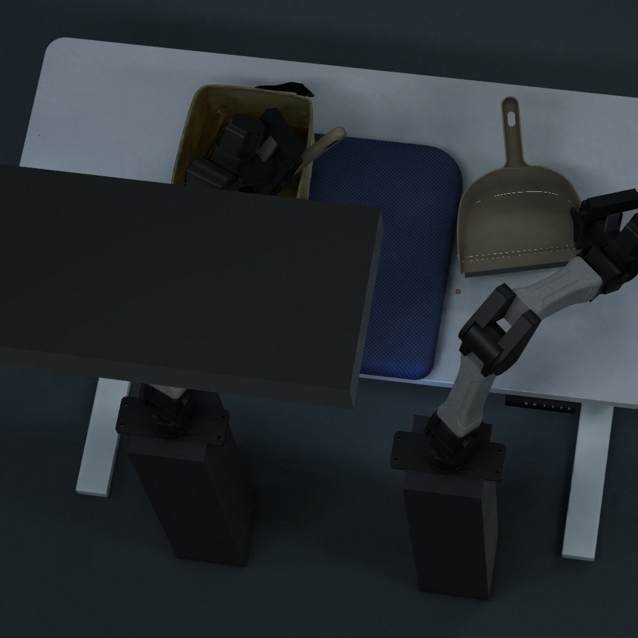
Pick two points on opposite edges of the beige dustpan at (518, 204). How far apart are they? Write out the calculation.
Physical span ≈ 30.8 cm
Endpoints: (517, 99), (519, 271)
Apparent span = √((519 − 517)² + (271 − 99)²) = 172 px
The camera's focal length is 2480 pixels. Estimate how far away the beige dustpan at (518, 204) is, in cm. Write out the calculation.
Distance from the camera = focal length × physical span / apparent span = 2480 × 30.8 / 172 = 444.1 cm
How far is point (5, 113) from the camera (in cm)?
547.0
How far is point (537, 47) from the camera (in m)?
5.422
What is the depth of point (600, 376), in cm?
435.5
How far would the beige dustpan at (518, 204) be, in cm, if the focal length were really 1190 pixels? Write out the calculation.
Distance from the camera = focal length × physical span / apparent span = 1190 × 30.8 / 172 = 213.1 cm
